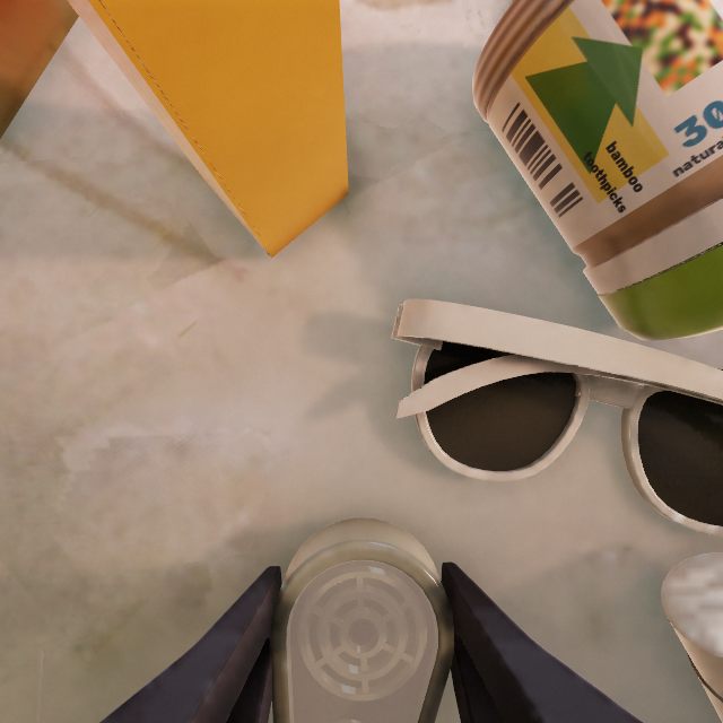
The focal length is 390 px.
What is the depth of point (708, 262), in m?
0.070
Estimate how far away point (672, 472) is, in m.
0.103
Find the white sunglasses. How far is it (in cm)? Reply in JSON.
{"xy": [497, 376], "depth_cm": 8.8}
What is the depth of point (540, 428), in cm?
10.3
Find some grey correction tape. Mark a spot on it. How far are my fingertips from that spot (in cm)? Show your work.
Where the fingertips would meet: at (361, 584), depth ≈ 9.9 cm
Grey correction tape: at (376, 607), depth ≈ 8.6 cm
Forward = object depth − fingertip depth = 8.6 − 9.9 = -1.3 cm
Right of the fingertips ≈ 0.3 cm
Down from the fingertips ≈ -0.2 cm
Distance = √(forward² + right² + down²) = √((-1.3)² + 0.3² + (-0.2)²) = 1.3 cm
